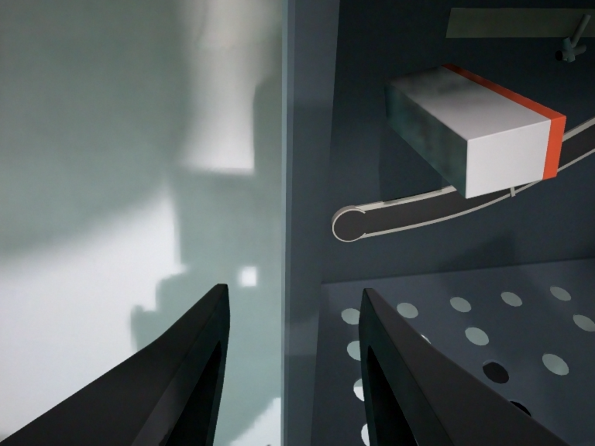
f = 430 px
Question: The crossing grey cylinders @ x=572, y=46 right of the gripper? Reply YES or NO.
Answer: YES

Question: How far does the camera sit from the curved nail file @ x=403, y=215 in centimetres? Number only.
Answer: 21.9

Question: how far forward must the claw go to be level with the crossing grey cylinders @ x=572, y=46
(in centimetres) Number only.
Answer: 11.2

